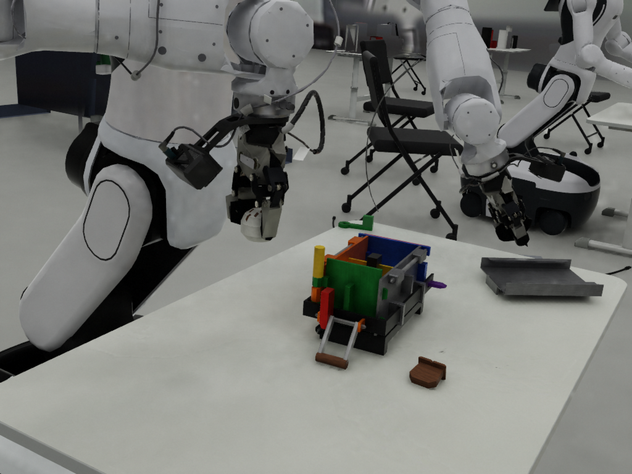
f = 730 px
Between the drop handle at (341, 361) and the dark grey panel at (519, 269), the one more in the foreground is the drop handle.
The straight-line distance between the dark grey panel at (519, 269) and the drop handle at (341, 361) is 51.9 centimetres.
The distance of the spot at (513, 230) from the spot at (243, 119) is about 63.8 centimetres.
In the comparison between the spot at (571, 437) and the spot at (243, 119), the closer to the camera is the spot at (243, 119).
